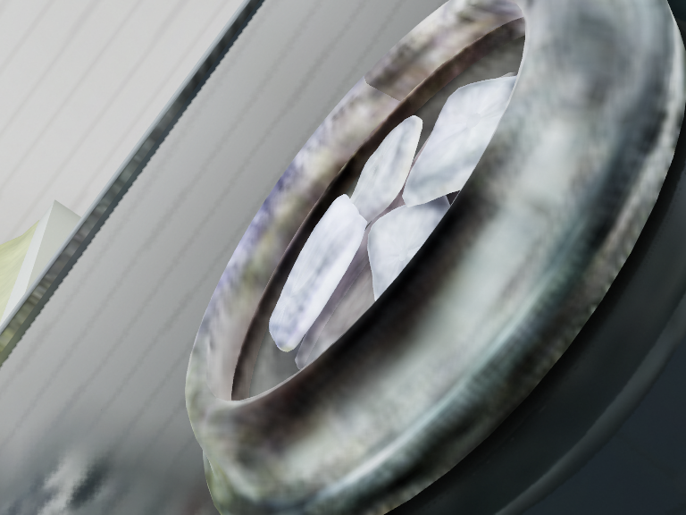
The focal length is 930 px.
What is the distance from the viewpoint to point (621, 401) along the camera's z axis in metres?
0.110

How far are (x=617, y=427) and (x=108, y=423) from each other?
0.224m

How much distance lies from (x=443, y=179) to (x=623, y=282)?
0.137ft

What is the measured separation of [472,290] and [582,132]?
0.027 m

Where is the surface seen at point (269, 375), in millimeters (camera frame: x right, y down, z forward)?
(-15, 24, 190)

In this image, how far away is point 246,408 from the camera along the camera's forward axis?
0.145 m

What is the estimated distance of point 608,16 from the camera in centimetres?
14.2

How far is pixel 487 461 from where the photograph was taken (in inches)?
4.87

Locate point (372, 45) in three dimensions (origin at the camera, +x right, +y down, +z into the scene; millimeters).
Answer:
(10, -71, 313)

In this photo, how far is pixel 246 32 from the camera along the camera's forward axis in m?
0.620

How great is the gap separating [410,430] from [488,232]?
2.8cm

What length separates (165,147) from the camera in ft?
1.997

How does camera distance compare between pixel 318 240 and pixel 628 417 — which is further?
pixel 318 240

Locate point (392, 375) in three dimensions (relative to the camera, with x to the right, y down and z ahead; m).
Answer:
(0.007, 0.016, 0.126)

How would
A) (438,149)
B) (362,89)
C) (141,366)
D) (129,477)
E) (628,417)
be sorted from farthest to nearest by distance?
1. (141,366)
2. (129,477)
3. (362,89)
4. (438,149)
5. (628,417)

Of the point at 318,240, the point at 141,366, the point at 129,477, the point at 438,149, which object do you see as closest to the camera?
the point at 438,149

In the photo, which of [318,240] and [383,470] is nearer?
[383,470]

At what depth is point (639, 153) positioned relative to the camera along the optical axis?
0.402ft

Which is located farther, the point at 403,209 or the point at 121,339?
the point at 121,339

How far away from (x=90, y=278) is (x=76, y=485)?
0.259 metres

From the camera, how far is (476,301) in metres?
0.122

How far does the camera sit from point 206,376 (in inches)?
6.96

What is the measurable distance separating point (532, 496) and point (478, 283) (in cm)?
2.8
